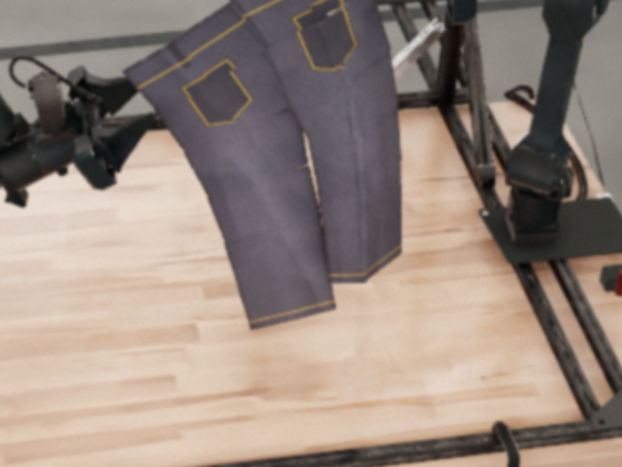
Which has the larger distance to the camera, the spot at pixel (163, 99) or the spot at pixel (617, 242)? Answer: spot at pixel (617, 242)
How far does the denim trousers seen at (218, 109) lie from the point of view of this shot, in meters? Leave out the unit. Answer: 2.05
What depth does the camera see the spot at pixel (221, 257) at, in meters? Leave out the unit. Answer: 2.43
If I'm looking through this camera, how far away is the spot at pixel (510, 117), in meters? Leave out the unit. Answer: 2.74
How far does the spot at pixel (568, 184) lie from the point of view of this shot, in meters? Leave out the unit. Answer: 2.38
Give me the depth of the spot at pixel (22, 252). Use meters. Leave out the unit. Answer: 2.42
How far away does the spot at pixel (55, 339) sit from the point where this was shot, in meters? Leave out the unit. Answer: 2.28
